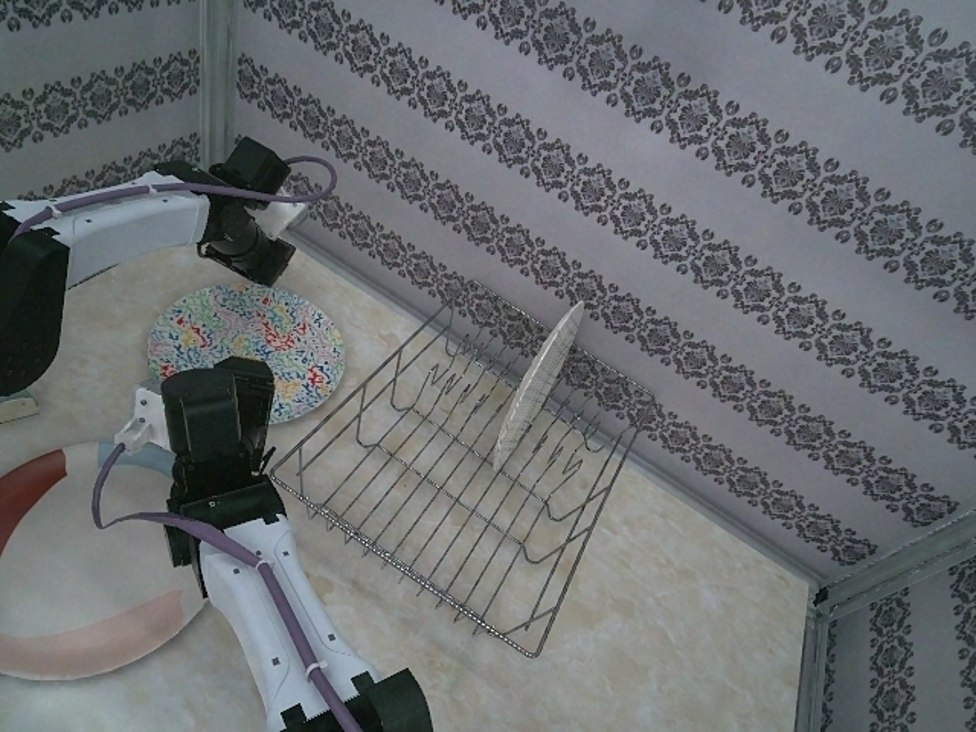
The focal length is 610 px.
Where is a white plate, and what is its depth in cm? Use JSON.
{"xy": [558, 354], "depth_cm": 90.7}
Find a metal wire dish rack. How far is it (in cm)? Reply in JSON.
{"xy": [401, 569], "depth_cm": 61.1}
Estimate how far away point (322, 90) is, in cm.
87.4
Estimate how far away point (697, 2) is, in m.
0.615
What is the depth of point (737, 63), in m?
0.629
